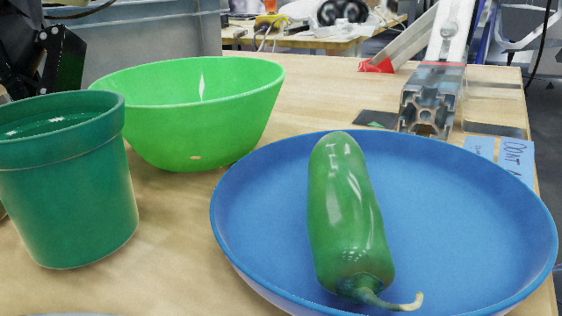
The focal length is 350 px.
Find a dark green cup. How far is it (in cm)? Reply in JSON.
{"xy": [57, 213], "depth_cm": 17.0}
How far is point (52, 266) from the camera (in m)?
0.185
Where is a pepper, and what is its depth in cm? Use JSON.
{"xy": [335, 218], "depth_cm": 16.0}
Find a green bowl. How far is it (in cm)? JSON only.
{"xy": [181, 123], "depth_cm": 23.2}
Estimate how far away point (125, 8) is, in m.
0.425
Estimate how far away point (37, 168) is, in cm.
15.7
